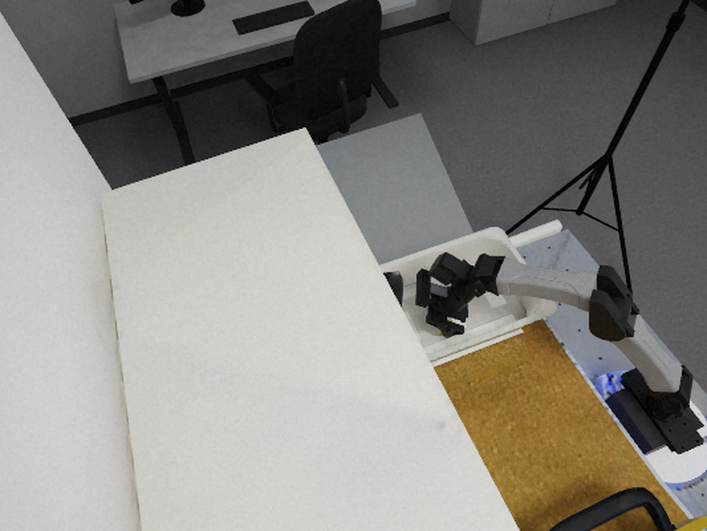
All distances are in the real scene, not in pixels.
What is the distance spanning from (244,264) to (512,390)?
2.634ft

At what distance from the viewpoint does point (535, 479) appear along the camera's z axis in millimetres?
1090

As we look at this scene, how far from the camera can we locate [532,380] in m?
1.215

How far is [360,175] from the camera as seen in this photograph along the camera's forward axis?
1.897 m

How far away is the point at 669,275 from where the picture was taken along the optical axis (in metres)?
2.500

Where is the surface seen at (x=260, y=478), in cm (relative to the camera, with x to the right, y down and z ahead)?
(-10.1, 23.1, 53.2)

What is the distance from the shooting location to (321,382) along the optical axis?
0.589 meters

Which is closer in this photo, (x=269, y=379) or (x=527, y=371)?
(x=269, y=379)

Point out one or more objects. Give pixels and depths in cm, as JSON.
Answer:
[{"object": "box drawer", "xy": [586, 519], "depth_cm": 90.2}]

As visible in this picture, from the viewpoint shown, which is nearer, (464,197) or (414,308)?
(414,308)

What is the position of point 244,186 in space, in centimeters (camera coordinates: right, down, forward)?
(-17.4, -12.7, 78.5)

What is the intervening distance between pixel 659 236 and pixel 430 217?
5.270ft

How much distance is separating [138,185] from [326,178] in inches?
12.34

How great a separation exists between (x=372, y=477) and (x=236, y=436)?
0.526 feet

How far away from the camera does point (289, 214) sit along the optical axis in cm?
74.4

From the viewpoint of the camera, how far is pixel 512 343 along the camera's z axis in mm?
1272

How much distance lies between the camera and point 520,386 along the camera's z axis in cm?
120.7

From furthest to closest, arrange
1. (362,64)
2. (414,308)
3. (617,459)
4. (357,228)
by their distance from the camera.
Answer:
(362,64) > (414,308) > (617,459) > (357,228)
